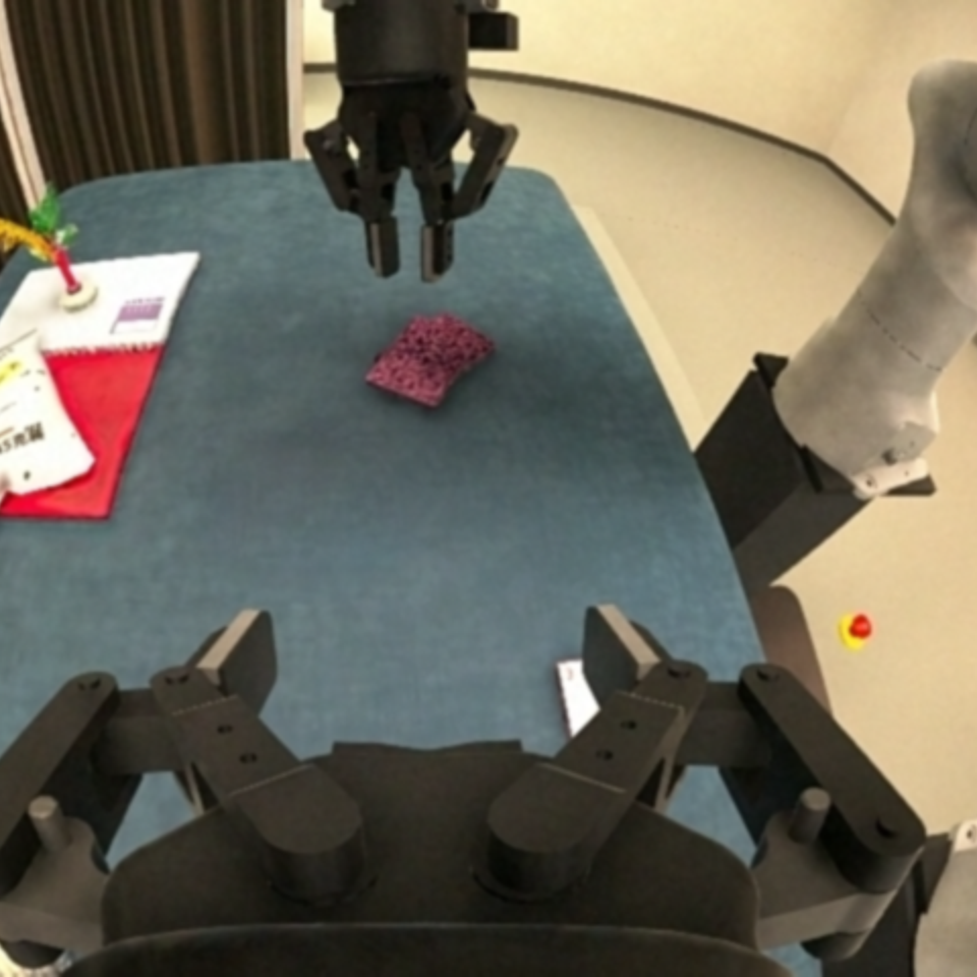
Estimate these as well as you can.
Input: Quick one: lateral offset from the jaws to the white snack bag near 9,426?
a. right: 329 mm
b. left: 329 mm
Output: b.
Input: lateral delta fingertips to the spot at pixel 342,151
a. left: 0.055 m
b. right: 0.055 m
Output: a.
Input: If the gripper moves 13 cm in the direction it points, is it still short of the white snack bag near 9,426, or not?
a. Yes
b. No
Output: a.
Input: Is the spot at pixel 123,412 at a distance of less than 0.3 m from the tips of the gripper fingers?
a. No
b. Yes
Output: a.
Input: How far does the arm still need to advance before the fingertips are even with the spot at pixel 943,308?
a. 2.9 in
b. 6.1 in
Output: b.
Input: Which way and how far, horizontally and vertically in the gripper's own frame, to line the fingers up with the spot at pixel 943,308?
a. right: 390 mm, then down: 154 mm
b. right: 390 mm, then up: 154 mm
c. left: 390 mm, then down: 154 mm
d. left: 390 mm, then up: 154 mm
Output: b.
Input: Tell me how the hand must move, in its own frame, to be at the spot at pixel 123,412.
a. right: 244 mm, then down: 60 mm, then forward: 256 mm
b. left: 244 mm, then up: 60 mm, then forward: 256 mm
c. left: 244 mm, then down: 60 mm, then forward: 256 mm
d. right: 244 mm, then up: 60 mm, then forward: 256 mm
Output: b.
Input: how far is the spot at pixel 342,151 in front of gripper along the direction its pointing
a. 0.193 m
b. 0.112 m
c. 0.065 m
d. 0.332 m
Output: a.
